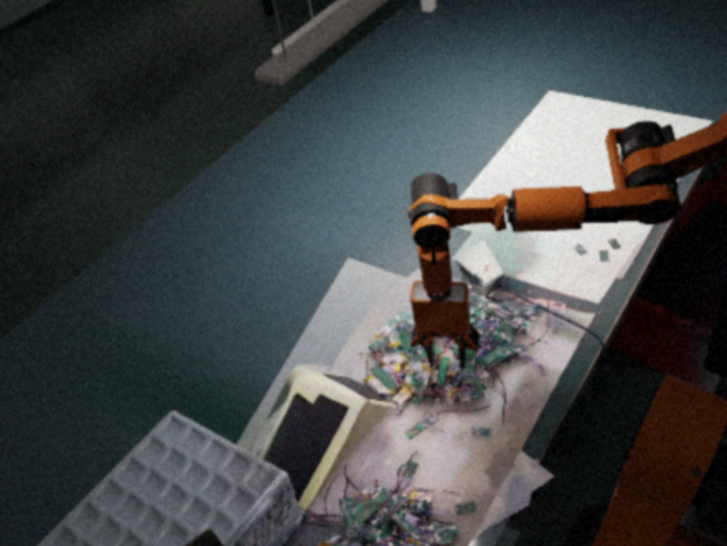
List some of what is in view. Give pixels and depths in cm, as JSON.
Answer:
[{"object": "pale work sheet", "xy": [493, 457], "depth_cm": 124.0}]

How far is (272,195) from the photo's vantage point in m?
1.878

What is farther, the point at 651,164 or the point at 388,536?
the point at 388,536

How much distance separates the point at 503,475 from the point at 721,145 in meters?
0.578

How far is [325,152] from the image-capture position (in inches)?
78.35

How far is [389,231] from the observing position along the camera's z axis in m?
1.713

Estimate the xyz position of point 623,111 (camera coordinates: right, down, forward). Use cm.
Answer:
(64.6, -40.0, 194.2)

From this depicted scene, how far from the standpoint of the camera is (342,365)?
4.700 feet

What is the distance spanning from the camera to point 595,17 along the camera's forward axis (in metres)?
2.343

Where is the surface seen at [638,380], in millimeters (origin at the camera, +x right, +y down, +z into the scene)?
(773, 302, 2163)

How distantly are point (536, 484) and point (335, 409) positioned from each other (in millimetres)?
341

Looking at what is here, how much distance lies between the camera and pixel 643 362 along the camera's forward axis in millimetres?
2195

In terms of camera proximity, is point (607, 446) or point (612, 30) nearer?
point (607, 446)

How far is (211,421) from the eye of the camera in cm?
137.2

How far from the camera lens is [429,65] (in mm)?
2264

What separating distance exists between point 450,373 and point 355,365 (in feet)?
0.603

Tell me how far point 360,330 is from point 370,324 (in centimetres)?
2.5

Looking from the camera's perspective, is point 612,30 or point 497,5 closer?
point 612,30
